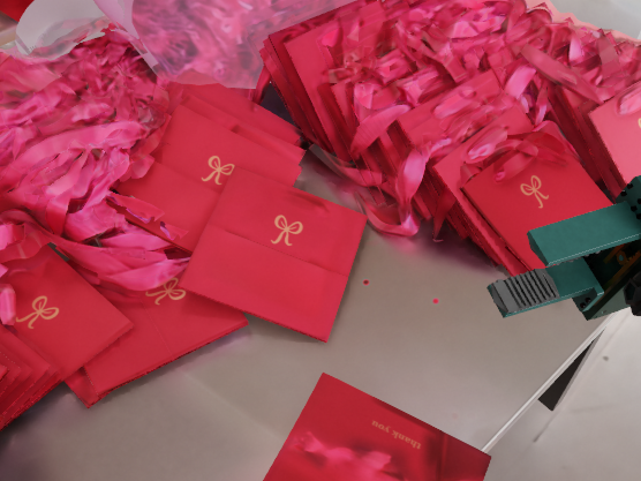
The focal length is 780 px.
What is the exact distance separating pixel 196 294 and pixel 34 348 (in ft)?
0.47

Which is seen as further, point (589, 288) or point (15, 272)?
point (15, 272)

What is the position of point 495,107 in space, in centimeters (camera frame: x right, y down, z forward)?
(18.3, -13.9, 81.2)

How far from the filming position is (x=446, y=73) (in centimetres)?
83.0

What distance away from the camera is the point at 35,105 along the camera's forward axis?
76.7cm

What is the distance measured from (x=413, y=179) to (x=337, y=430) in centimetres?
28.7

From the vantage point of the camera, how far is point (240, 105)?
2.722 ft

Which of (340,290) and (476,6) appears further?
(476,6)

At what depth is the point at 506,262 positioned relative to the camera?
761mm

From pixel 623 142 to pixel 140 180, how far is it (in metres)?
0.50

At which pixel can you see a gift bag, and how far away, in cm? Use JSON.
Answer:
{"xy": [77, 382], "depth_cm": 66.9}

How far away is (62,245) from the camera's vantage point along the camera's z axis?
2.355ft

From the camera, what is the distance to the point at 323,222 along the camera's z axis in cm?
76.8

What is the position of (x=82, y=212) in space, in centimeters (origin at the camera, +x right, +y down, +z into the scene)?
(-21.1, -2.5, 70.7)

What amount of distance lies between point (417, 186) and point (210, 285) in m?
0.23

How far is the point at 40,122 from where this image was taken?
764mm

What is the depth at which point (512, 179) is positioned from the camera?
0.78 m

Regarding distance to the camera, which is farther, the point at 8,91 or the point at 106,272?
the point at 8,91
